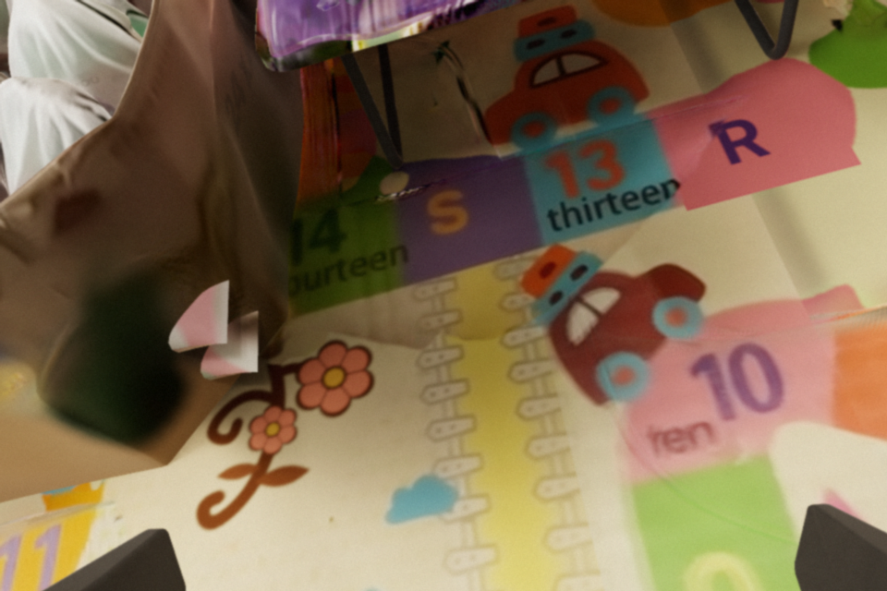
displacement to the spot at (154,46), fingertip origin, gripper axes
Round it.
20 centimeters to the left / 4 centimeters up / 39 centimeters forward
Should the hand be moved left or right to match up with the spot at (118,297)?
Left
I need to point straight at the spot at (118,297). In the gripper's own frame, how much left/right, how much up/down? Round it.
23 centimeters to the left / 10 centimeters down
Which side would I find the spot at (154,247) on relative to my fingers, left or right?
Left
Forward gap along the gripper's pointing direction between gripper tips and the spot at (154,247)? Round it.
36 centimeters
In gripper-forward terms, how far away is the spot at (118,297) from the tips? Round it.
34 centimeters
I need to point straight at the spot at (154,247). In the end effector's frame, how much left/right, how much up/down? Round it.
21 centimeters to the left / 8 centimeters down
